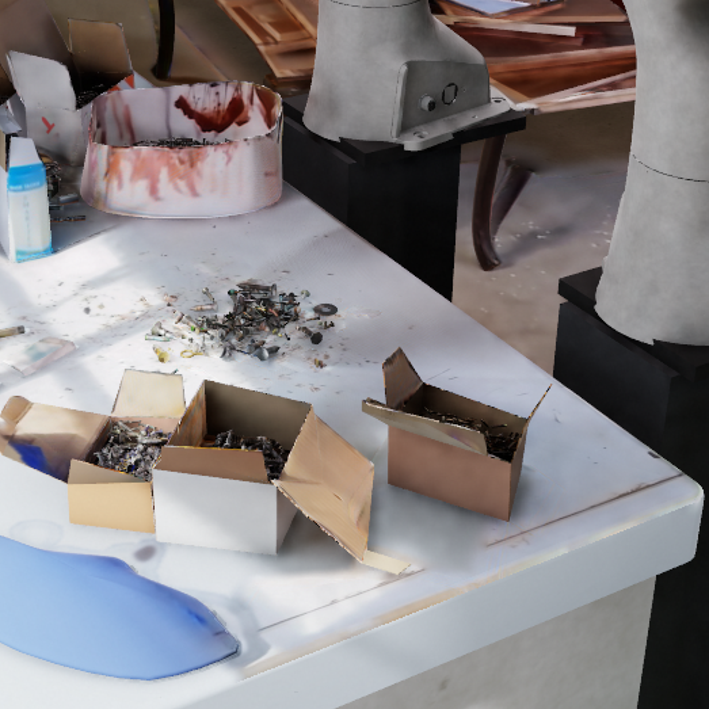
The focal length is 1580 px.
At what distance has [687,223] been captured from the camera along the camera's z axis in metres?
1.229

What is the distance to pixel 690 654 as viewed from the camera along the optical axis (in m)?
1.443

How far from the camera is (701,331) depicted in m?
1.259

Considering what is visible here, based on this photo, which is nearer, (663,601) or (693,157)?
(693,157)

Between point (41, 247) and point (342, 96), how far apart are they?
375 millimetres

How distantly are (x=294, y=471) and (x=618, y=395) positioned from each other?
1.256 ft

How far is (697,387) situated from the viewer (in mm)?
1272

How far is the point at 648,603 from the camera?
1.166 meters

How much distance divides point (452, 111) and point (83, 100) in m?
0.382

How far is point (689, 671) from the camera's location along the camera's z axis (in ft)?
4.774

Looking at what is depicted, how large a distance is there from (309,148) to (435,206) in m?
0.148

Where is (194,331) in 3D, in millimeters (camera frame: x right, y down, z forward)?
(-130, -19, 1284)

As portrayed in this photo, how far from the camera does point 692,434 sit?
129.6 centimetres

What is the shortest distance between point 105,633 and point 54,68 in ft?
2.463

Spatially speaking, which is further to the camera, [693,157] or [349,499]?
[693,157]

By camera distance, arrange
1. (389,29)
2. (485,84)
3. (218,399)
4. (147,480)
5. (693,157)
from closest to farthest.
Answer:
(147,480), (218,399), (693,157), (389,29), (485,84)

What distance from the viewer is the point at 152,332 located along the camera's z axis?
1.278 metres

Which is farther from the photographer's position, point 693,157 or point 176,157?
point 176,157

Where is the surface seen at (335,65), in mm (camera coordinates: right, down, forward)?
(-19, -292, 1599)

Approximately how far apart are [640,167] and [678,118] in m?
0.060

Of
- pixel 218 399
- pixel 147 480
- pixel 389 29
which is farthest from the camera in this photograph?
pixel 389 29

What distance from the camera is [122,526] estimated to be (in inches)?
41.55

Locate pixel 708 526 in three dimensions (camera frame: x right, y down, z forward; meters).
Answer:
(0.305, 0.148, 1.368)
